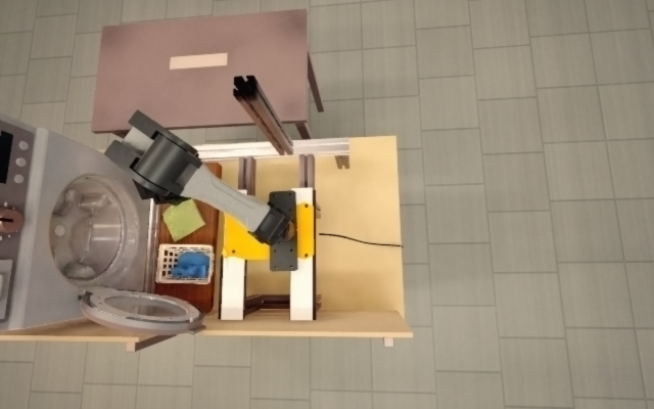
<question>Pick the farther one: the washing machine door at <159, 321> or the blue cloth at <186, 269>.</question>
<answer>The blue cloth.</answer>
<question>Is the point at <13, 399> in front of the green cloth at <187, 219>, as seen from the camera?</question>
<answer>No.</answer>
<question>From the camera, how far is the cream plastic basket at <211, 269>, in centimeters?</question>
<answer>92 cm.</answer>
<question>I'd like the distance from the camera to the point at <261, 393>. (in centimeters)</question>
<answer>174 cm.</answer>
<question>Where along the depth axis is the point at <480, 398>, counting from the camera, in centimeters?</question>
<answer>163 cm.</answer>
